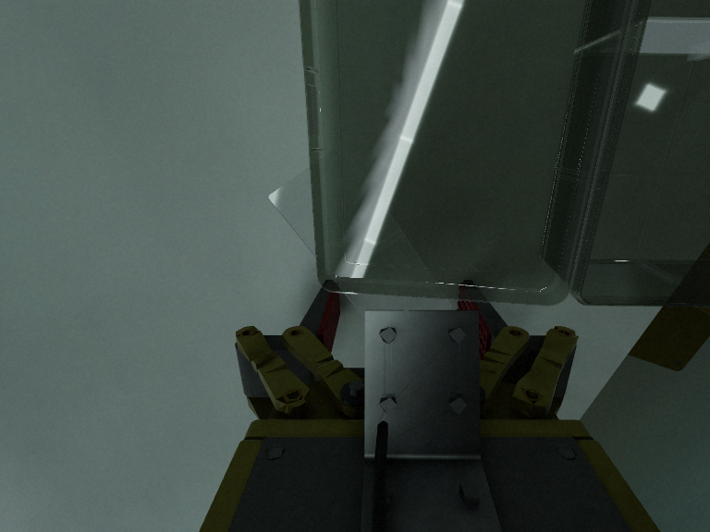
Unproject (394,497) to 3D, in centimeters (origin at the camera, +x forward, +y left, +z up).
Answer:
(7.2, -0.9, -4.8)

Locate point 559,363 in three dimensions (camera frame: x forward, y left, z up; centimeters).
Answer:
(11.7, -7.3, -3.5)

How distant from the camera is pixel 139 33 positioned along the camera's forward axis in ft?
0.552

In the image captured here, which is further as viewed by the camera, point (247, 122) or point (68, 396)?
point (68, 396)

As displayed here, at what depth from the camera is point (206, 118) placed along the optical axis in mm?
179

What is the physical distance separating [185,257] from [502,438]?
0.187 metres

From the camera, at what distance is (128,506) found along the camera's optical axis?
11.44 inches

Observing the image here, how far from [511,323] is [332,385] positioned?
0.140m

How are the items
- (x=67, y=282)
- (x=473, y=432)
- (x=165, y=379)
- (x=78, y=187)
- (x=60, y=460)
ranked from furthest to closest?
(x=60, y=460) → (x=165, y=379) → (x=67, y=282) → (x=78, y=187) → (x=473, y=432)

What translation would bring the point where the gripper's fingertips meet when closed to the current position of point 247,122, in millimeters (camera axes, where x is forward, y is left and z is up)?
(-33, 80, 88)

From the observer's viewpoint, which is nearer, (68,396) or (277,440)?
(277,440)

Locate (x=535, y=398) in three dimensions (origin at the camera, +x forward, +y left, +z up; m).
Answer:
(0.104, -0.057, -0.042)

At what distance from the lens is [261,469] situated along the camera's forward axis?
83mm

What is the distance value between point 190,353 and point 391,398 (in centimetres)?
19.1

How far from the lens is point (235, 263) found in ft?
0.677

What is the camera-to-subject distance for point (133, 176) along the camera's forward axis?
19.3 centimetres

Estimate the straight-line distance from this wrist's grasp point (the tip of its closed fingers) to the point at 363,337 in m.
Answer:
0.036

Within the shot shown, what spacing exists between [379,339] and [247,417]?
20.5 centimetres

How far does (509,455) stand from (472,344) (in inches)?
1.14

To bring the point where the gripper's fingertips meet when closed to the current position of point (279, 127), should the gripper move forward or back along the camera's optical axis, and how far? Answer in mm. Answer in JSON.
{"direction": "back", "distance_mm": 33}

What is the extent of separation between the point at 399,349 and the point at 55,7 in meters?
0.216

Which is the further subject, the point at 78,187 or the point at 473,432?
the point at 78,187

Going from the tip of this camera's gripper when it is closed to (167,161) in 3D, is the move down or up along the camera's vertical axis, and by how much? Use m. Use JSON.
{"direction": "up", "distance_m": 0.071}

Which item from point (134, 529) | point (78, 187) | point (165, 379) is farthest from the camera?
point (134, 529)

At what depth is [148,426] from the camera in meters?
0.257

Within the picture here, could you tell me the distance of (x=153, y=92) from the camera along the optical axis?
17.7 centimetres

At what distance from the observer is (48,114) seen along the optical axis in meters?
0.185
